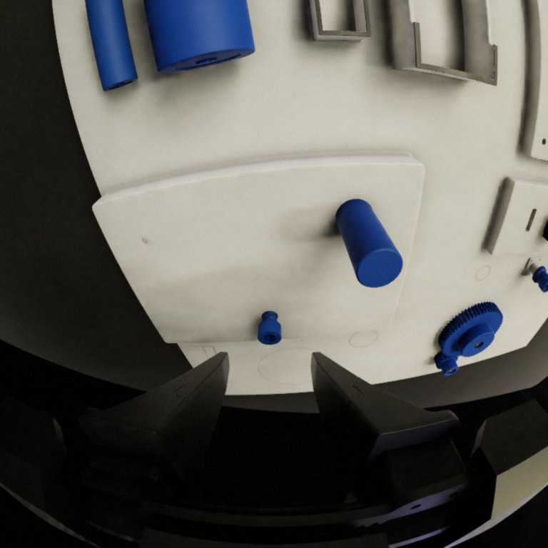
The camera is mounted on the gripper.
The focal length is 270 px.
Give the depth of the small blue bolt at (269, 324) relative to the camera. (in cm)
Roughly 13.8 centimeters.

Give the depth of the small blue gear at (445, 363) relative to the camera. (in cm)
Roughly 19.8 centimeters.

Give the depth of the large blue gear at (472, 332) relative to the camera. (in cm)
Roughly 16.7 centimeters.

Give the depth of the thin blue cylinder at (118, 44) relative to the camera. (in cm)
Roughly 6.1 centimeters.

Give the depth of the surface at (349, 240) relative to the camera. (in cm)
Roughly 9.1 centimeters.

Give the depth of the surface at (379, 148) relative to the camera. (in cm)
Roughly 10.2 centimeters.

